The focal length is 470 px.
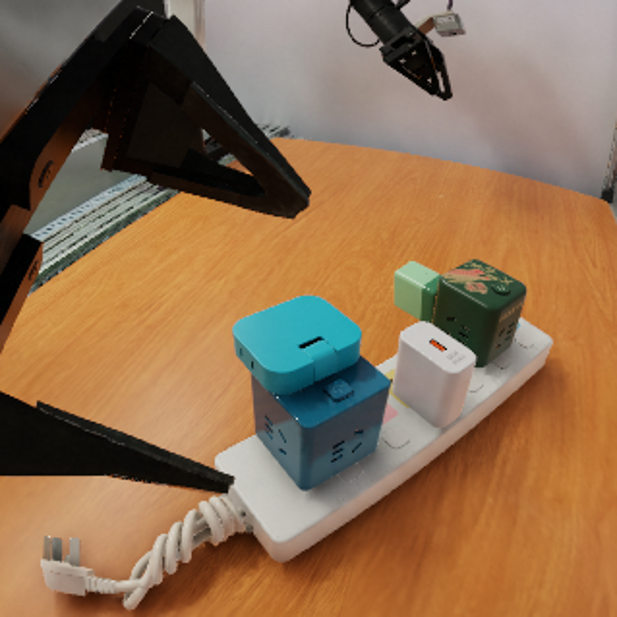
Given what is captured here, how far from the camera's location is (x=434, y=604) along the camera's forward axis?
23.2cm

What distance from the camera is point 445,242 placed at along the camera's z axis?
1.920 feet

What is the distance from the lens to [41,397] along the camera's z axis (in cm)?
35.8

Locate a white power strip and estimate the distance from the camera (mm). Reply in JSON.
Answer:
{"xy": [250, 461], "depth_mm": 282}

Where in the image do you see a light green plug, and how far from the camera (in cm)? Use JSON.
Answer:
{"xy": [420, 306], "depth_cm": 38.9}

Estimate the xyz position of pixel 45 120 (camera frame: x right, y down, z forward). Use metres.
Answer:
(-0.058, -0.046, 0.092)

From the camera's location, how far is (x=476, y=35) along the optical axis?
775 millimetres

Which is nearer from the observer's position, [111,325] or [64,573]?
[64,573]

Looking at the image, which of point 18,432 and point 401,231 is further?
point 401,231

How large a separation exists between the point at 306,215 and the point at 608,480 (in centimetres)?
48.7

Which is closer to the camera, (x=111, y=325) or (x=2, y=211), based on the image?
(x=2, y=211)

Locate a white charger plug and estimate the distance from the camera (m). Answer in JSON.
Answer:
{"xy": [440, 401], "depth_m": 0.292}

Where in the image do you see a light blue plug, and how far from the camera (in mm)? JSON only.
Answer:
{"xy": [285, 339], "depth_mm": 261}

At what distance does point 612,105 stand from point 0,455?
1.007m

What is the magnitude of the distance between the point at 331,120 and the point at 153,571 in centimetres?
98.4

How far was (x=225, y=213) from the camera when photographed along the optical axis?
653 millimetres

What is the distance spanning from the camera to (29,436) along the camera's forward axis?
7.6 cm

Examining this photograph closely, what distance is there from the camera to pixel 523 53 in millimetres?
753

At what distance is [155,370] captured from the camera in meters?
0.390

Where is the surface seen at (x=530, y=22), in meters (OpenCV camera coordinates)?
(0.435, -0.532, 0.712)

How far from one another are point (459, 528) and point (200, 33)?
77.2 centimetres
